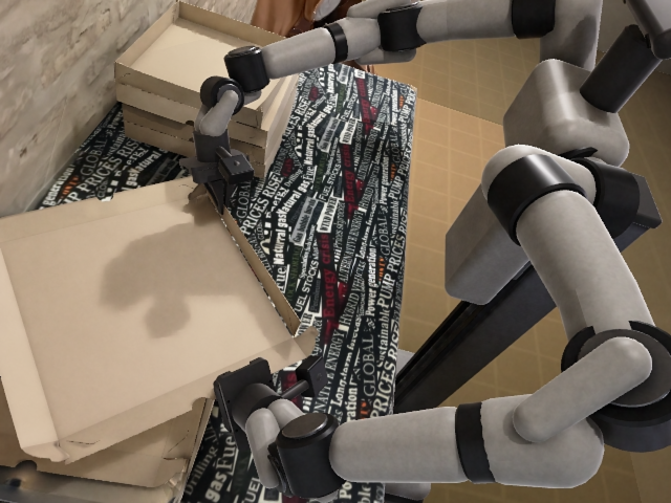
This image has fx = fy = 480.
Pick the farther one: the spot at <279, 27> or the spot at <144, 36>.
the spot at <279, 27>

From this vantage point, how far off is the spot at <591, 339>, in centimeters?
38.0 centimeters

Compare the depth of the spot at <583, 322> and the spot at <461, 346>. Which is farther?
the spot at <461, 346>

The spot at <234, 332> further away than the spot at <669, 31>? Answer yes or no.
yes

